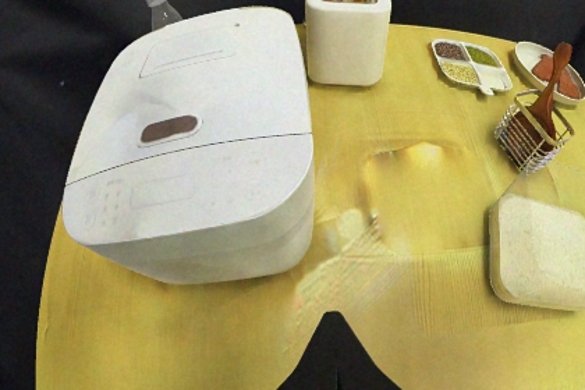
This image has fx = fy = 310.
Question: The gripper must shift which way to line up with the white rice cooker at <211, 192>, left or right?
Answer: left

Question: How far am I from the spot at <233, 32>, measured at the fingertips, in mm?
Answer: about 318 mm

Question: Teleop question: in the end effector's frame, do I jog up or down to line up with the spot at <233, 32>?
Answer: up

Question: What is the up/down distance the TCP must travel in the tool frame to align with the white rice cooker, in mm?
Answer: 1 mm up

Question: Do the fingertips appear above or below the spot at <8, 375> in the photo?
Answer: above

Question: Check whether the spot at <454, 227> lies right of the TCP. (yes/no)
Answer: yes

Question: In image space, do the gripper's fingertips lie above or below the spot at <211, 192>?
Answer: below

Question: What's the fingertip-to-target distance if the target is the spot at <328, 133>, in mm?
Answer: about 407 mm

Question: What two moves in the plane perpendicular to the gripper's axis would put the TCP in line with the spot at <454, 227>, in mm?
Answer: 173 mm right, 102 mm down

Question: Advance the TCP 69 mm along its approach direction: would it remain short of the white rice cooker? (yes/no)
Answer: yes

